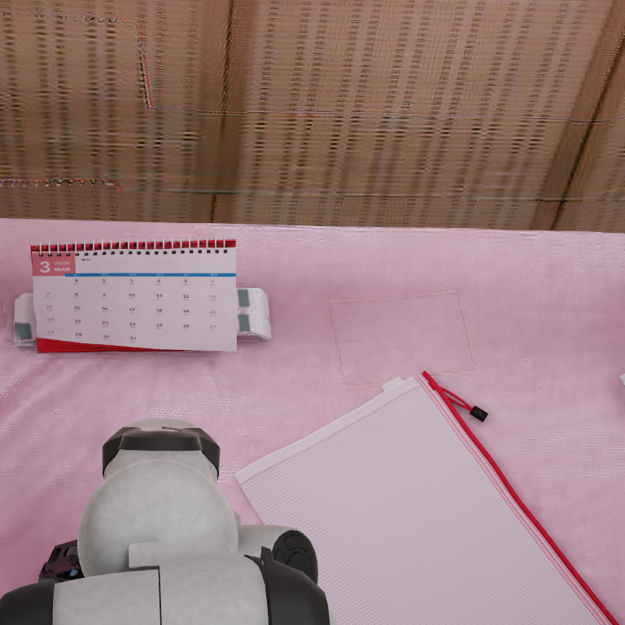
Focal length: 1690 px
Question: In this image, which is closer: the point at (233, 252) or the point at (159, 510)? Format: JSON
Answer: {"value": "point at (159, 510)"}

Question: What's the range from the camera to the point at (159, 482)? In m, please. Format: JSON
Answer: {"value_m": 1.08}

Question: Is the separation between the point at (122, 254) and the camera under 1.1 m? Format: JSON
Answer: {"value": false}

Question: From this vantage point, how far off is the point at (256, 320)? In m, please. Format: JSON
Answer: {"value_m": 1.83}

